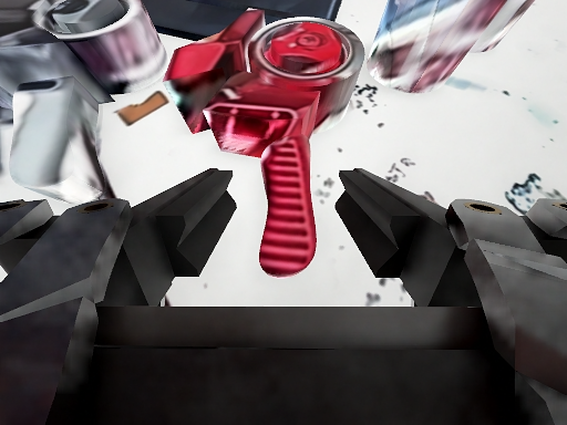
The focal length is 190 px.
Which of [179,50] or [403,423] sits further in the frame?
[179,50]

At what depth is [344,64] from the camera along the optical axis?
0.16 metres

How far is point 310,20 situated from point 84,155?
9.33 inches

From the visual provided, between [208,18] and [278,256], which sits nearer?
[278,256]

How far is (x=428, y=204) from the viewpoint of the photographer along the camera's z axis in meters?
0.06

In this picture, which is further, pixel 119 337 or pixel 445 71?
pixel 445 71

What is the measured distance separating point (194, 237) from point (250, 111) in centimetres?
11.5

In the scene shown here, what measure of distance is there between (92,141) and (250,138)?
0.511 ft

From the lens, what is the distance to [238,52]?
16.9 cm

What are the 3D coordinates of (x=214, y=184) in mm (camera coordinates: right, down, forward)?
(-28, -11, 76)

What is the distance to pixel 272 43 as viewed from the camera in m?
0.16

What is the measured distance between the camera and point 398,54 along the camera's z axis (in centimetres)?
19.3

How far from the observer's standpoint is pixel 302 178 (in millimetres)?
137

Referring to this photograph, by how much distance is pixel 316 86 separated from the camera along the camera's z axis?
0.15 meters

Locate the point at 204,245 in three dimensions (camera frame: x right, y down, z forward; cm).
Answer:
(-2.8, 1.1, 6.7)

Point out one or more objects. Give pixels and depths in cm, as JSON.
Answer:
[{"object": "red tape gun", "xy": [267, 68], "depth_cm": 15.5}]

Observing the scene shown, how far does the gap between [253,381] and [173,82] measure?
0.636ft

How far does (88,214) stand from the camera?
3.8cm
